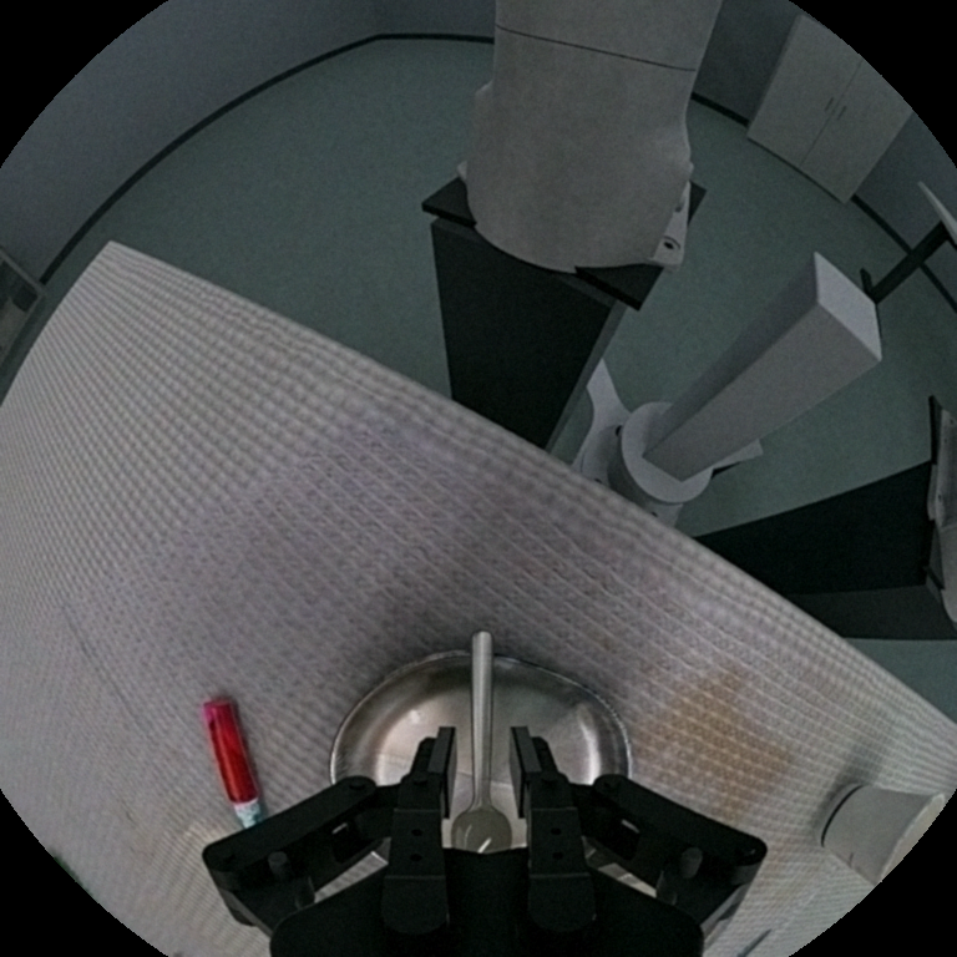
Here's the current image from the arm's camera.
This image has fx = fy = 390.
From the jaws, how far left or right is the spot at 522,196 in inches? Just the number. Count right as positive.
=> 0.9
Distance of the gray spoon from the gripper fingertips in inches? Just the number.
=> 2.5
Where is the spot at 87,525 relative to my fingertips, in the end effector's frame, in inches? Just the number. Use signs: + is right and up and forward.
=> [-10.7, 3.2, 1.4]
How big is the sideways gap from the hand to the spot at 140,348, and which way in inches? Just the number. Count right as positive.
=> -10.2
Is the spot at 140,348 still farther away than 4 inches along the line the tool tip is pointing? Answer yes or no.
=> no
